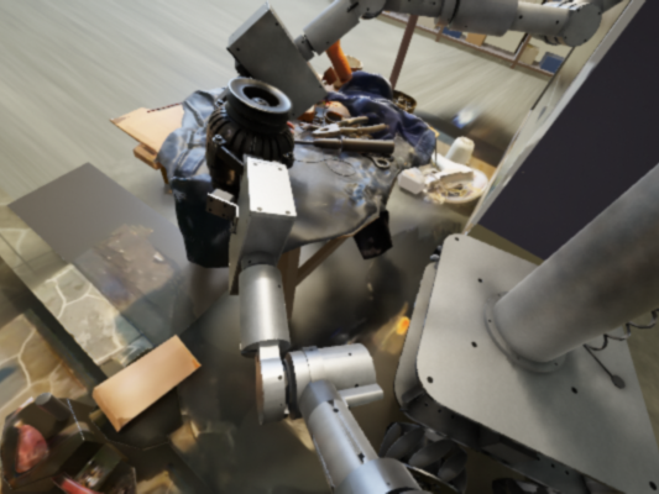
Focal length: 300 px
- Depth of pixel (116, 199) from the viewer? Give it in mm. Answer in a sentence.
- It's 1089 millimetres away.
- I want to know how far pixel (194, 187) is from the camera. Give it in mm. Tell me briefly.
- Around 543 millimetres.
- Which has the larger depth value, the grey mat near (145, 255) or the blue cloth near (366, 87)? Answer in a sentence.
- The grey mat is further.
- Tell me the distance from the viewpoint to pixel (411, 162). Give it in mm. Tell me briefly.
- Around 740 millimetres.
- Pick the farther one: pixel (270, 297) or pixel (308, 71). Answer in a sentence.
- Pixel (308, 71) is deeper.
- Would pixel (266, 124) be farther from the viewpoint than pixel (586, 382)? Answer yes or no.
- No.
